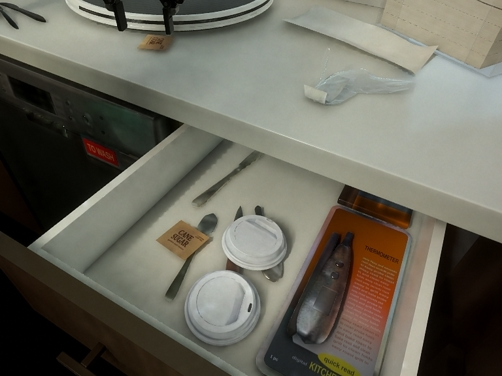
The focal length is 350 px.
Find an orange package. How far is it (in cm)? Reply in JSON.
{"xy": [364, 252], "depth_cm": 50.5}
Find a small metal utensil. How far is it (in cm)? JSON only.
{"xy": [175, 287], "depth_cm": 45.6}
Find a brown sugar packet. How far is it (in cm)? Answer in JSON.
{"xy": [157, 44], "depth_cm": 61.8}
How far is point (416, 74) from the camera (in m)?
0.59
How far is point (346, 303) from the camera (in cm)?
44.7
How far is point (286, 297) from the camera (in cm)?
45.1
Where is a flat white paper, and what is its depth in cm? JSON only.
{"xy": [357, 32], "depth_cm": 70.9}
